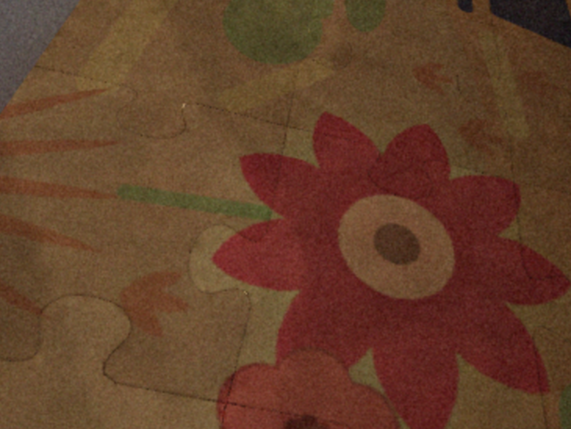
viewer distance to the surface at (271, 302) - 85 millimetres
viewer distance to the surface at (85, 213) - 88 millimetres
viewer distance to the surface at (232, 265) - 88 millimetres
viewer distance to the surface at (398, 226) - 97 millimetres
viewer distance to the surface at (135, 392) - 75 millimetres
